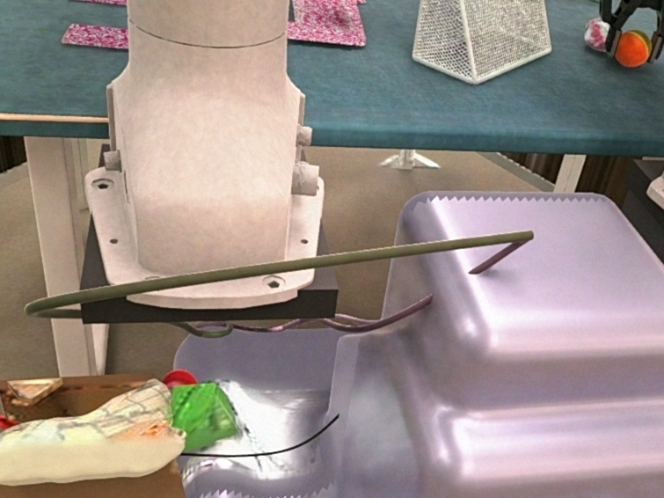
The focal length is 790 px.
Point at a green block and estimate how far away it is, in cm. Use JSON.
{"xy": [193, 401], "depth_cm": 87.1}
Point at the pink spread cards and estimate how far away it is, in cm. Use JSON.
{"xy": [351, 9], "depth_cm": 109.4}
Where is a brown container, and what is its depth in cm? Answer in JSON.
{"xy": [80, 497], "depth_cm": 80.8}
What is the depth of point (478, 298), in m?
0.563
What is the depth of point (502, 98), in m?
0.930
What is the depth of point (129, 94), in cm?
54.9
